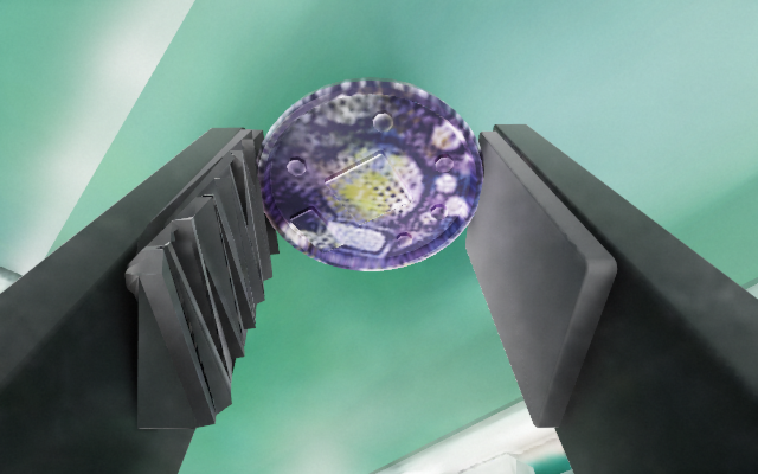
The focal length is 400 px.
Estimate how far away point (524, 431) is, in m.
0.28
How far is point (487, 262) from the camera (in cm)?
7.4
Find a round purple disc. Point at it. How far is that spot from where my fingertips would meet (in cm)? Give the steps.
Where the fingertips would meet: pixel (370, 194), depth ≈ 8.5 cm
Round purple disc: pixel (328, 191), depth ≈ 7.9 cm
Forward = object depth - fingertip depth = 7.9 - 8.5 = -0.6 cm
Right of the fingertips ≈ -0.8 cm
Down from the fingertips ≈ 0.0 cm
Total distance = sqrt(forward^2 + right^2 + down^2) = sqrt((-0.6)^2 + (-0.8)^2 + 0.0^2) = 1.0 cm
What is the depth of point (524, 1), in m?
0.12
